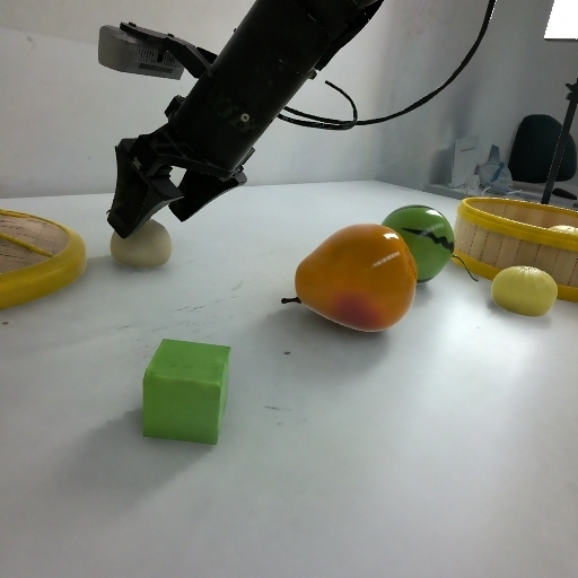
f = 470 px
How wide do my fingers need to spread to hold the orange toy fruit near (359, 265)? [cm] 8.2 centimeters
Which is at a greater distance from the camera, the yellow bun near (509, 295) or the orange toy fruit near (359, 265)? the yellow bun
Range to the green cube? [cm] 20.8 centimeters
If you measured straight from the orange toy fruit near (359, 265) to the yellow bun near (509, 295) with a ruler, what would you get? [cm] 18.9 centimeters
